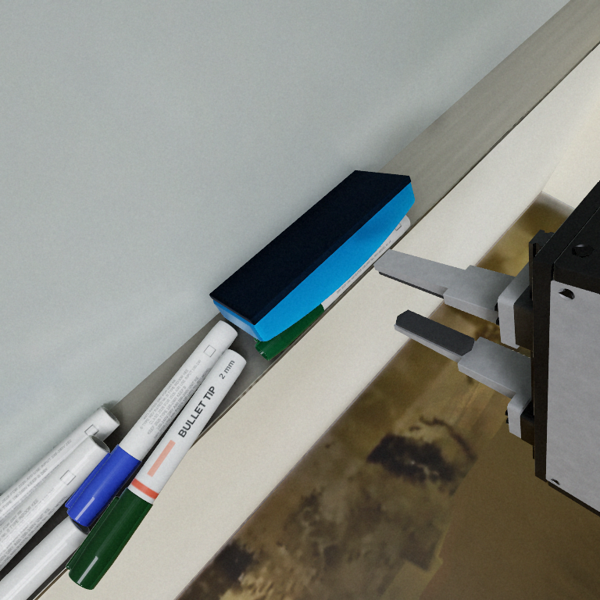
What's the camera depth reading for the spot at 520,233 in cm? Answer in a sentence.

In camera coordinates, the spot at 520,233 has a depth of 130.2 centimetres.

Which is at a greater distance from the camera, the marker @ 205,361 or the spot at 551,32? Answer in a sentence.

Of the pair the marker @ 205,361 and the spot at 551,32, the one farther out is the spot at 551,32.

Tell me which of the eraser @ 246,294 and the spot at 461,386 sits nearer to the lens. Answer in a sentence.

Of the eraser @ 246,294 and the spot at 461,386, the shallower in depth is the eraser @ 246,294.

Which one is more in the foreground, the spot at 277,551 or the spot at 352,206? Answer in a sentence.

Between the spot at 277,551 and the spot at 352,206, the one closer to the camera is the spot at 352,206.

